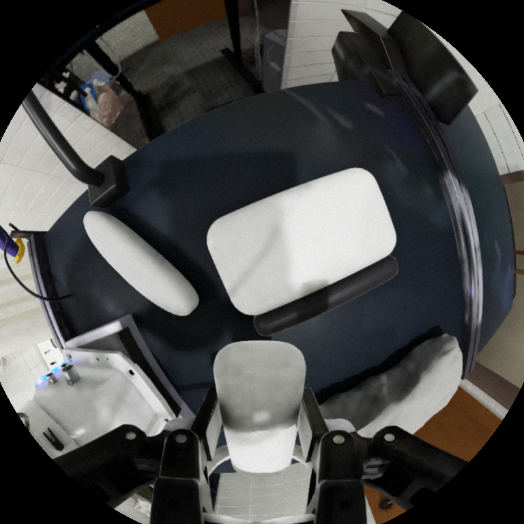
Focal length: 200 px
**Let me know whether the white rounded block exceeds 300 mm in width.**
no

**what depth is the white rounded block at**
152 mm

